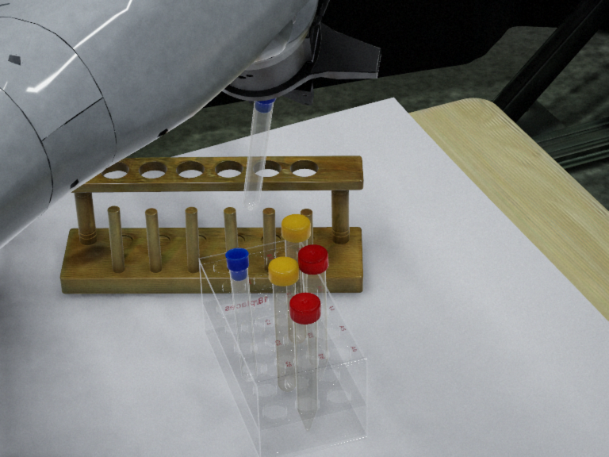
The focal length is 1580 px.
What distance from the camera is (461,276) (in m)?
1.263

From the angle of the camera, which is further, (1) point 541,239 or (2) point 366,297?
(1) point 541,239

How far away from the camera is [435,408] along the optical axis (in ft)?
3.737

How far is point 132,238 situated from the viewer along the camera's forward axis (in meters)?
1.283

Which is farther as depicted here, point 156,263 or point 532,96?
point 532,96

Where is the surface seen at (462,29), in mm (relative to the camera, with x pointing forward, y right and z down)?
(2362, 237, -298)

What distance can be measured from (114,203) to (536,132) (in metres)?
1.254

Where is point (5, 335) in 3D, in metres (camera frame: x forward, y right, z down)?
(1.216, -0.231, 0.082)

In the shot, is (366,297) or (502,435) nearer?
(502,435)

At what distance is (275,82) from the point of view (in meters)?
0.929

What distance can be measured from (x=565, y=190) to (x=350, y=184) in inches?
10.04

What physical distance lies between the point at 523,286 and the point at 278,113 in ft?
4.486

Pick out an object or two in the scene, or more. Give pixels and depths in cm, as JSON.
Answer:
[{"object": "red capped tube", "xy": [306, 352], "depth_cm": 106.0}, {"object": "blue capped tube", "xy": [263, 121], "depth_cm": 105.9}, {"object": "brown wooden rack", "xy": [92, 265], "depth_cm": 125.5}]

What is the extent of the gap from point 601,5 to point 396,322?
1.194 meters

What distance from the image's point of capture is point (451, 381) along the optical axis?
45.79 inches

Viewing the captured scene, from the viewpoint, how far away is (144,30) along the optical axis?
2.234 feet

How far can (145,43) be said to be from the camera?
2.237 ft

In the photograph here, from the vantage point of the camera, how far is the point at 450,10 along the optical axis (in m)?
2.336
